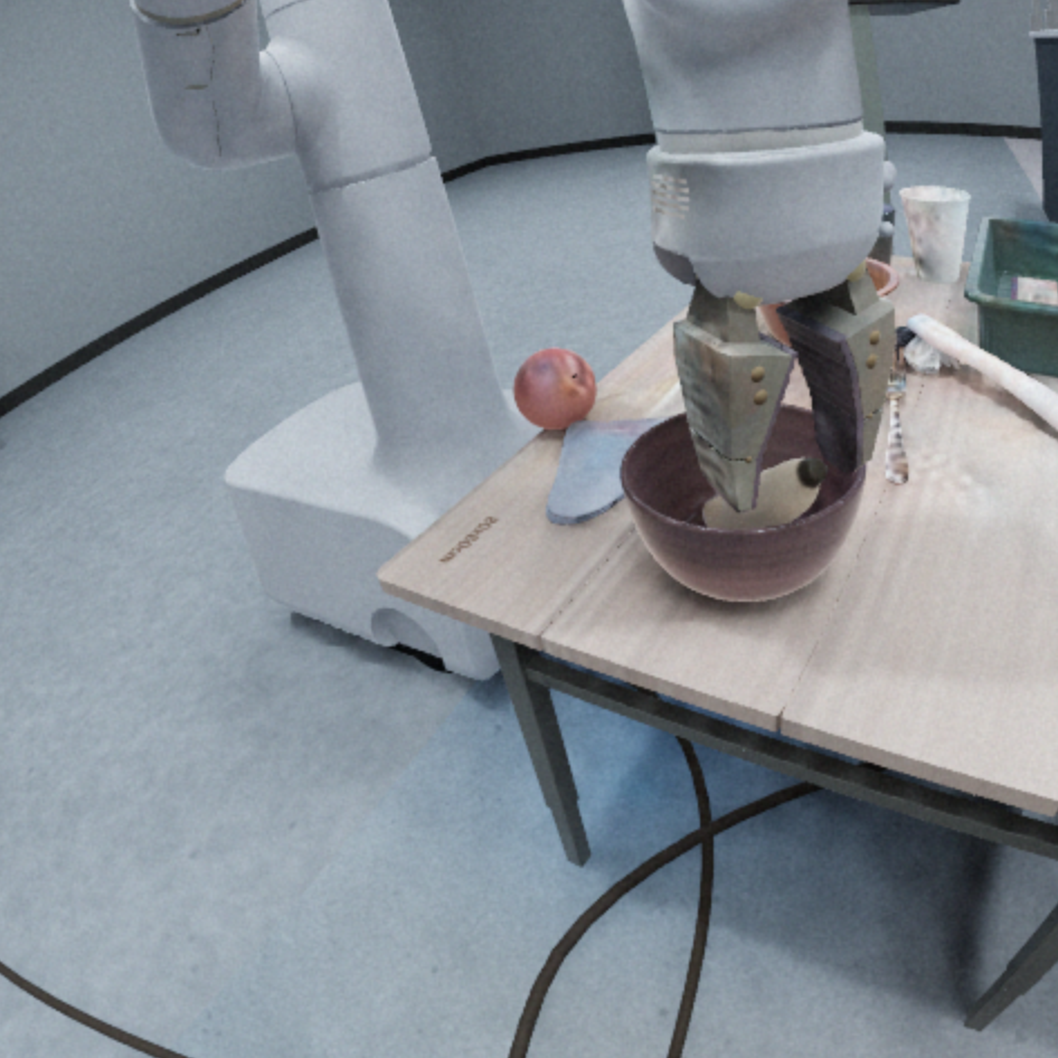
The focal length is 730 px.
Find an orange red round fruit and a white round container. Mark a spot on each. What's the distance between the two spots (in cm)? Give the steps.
Orange red round fruit: pixel (549, 381), depth: about 59.2 cm
White round container: pixel (931, 213), depth: about 68.0 cm
Difference in the image plane: about 51.7 cm
Depth difference = 68.0 - 59.2 = 8.8 cm
Distance = sqrt(difference in the image plane^2 + depth difference^2) = sqrt(51.7^2 + 8.8^2) = 52.4 cm
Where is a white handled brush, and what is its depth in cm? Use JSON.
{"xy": [918, 345], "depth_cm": 56.8}
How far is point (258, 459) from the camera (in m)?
1.110
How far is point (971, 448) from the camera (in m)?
0.465
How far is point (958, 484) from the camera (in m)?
0.438
